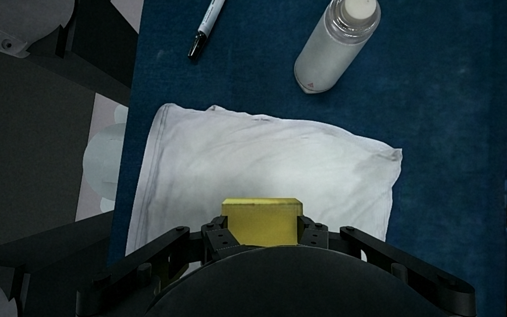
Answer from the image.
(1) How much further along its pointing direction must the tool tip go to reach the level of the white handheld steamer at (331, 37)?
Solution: 0.4 in
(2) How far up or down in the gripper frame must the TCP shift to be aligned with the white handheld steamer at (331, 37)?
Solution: up: 7.5 in
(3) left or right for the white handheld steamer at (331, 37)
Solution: right
